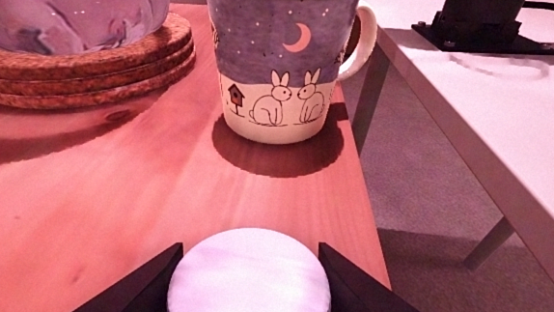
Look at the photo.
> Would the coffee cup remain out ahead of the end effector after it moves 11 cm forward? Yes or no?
no
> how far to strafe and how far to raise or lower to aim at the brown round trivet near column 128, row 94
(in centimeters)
9.5 cm to the left, then 4.8 cm up
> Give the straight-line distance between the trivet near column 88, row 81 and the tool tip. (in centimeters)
about 16.7 cm
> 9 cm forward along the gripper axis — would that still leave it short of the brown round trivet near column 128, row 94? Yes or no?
yes
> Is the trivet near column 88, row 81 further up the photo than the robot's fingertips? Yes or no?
yes
